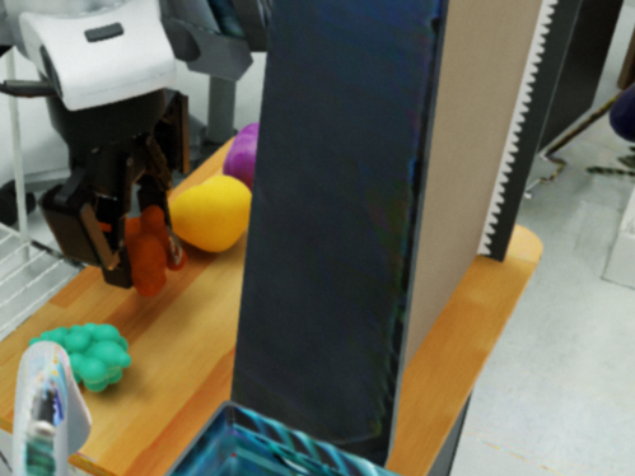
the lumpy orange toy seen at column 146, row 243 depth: 28.3 inches.
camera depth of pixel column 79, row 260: 26.6 inches.
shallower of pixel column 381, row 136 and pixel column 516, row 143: Pixel column 381, row 136.
